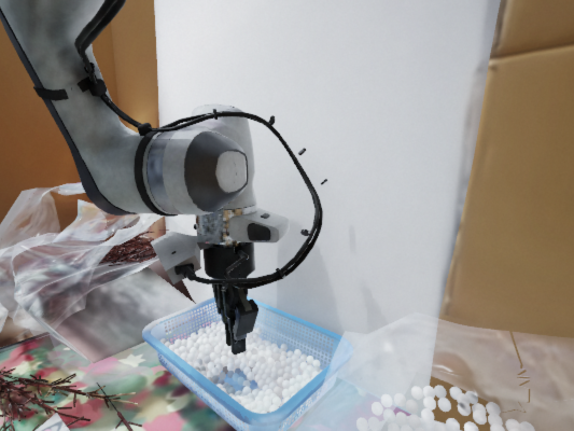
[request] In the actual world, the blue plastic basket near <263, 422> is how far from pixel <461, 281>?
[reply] 10.1 inches.
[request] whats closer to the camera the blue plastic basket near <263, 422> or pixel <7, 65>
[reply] The blue plastic basket near <263, 422>.
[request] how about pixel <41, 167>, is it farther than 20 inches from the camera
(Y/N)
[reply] Y.
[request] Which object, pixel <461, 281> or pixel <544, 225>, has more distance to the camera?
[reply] Pixel <461, 281>.
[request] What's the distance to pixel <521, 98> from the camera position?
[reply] 12.2 inches.
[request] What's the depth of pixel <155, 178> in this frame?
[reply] 12.2 inches.
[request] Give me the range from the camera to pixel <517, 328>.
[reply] 12.9 inches.
